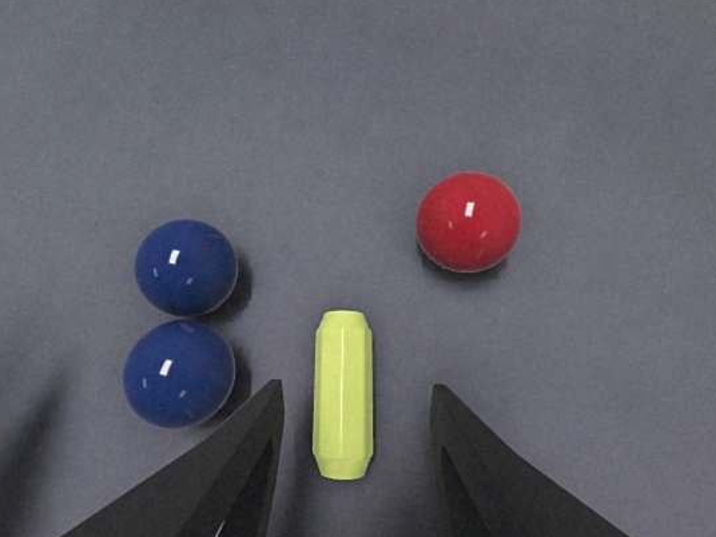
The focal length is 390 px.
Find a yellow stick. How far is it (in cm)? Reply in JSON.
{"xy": [343, 433], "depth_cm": 11.7}
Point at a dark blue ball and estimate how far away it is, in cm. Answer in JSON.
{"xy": [190, 373], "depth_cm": 11.3}
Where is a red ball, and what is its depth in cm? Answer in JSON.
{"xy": [474, 210], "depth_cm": 11.8}
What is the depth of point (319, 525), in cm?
12.8
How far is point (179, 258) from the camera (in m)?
0.12
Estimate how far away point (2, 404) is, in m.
0.15
